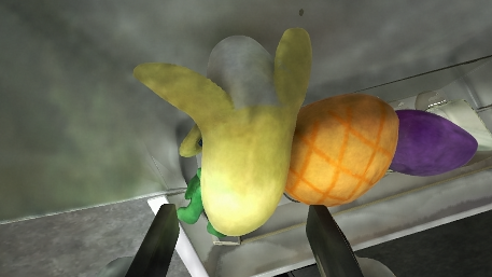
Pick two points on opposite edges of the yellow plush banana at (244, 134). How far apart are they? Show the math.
True size ≈ 10.1 cm
Endpoints: (217, 43), (270, 216)
Size in the image = √((270 − 217)² + (216 − 43)²) = 181 px
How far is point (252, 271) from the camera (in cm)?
15.2
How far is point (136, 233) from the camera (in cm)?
133.2
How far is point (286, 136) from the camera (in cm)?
9.7
